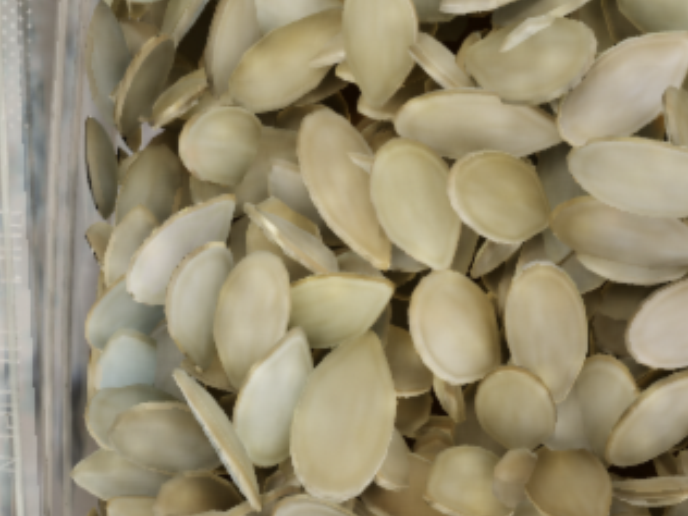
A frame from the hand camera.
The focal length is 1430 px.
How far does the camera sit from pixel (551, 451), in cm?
Approximately 18.5cm.
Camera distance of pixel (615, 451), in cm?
Approximately 17.9cm.
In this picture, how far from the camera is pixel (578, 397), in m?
Approximately 0.182m.
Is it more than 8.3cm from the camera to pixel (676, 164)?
Yes.
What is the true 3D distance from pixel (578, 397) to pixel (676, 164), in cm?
Approximately 3.4cm.
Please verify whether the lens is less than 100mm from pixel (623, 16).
No.
